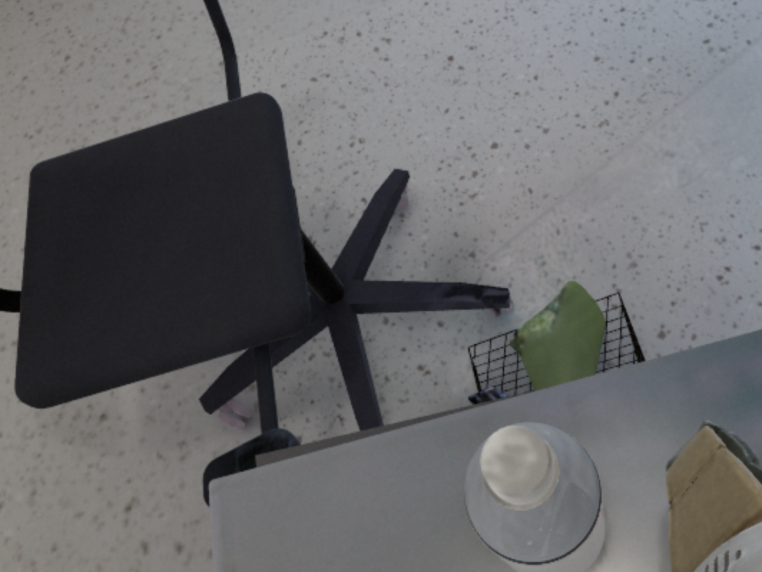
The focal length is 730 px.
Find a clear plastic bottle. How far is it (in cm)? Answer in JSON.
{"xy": [512, 468], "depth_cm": 28.8}
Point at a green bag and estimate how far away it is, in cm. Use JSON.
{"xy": [577, 334], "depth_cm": 134.6}
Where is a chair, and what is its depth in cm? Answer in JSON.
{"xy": [202, 257], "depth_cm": 105.5}
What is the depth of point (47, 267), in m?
1.103
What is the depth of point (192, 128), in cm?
117.4
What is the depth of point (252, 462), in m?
0.725
